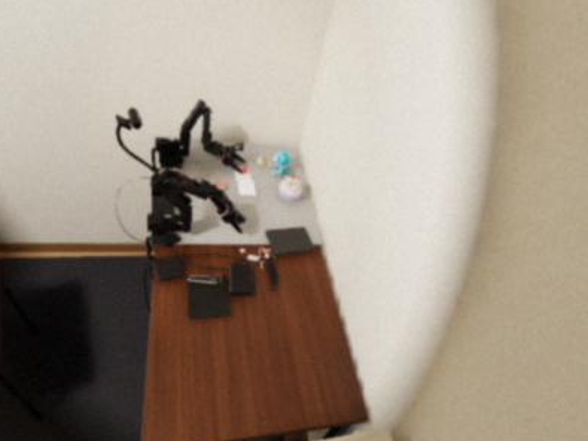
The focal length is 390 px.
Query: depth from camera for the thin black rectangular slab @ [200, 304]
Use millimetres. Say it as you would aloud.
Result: one thousand one hundred twenty-three millimetres
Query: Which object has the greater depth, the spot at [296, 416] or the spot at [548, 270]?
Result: the spot at [296, 416]
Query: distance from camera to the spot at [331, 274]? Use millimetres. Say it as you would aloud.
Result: one thousand three hundred forty-nine millimetres
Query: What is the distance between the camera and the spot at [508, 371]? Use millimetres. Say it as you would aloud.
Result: five hundred fifty-eight millimetres
